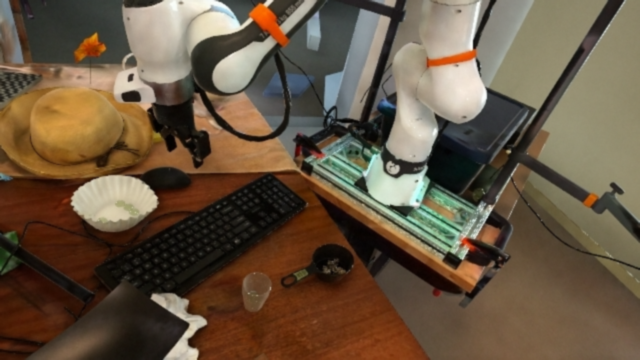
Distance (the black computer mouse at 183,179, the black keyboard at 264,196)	19.4 centimetres.
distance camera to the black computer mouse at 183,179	91.0 centimetres.
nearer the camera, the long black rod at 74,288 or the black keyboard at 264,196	The long black rod.
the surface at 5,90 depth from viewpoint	103.1 centimetres.
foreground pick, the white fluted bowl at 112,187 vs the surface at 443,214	The white fluted bowl at 112,187.
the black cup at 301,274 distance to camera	75.3 centimetres.
